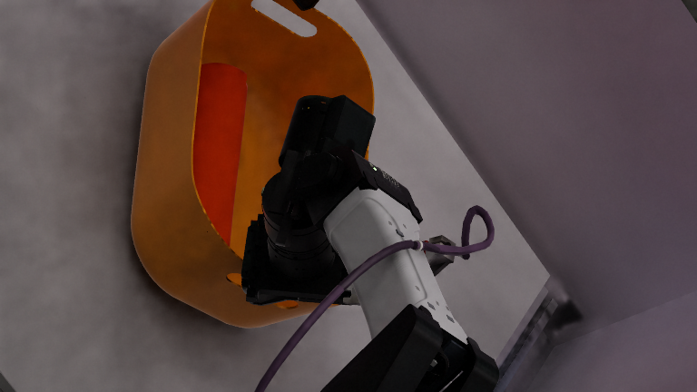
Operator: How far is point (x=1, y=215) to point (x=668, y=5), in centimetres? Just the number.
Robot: 72
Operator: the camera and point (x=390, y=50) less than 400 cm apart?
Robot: Yes.
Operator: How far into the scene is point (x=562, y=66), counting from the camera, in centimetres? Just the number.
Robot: 255
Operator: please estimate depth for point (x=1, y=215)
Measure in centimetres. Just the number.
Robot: 215
